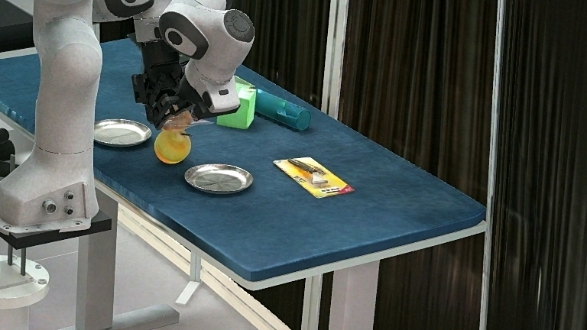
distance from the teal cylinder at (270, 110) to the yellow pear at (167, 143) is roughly 1.2 feet
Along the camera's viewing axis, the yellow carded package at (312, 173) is 13.9 feet out.
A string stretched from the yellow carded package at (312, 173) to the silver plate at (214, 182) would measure 0.7 feet.
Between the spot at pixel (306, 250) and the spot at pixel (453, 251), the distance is 2.5 feet.
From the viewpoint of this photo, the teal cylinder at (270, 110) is 15.0 feet away.
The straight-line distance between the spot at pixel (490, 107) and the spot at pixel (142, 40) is 2.5 feet.
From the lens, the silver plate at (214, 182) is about 13.9 feet away.
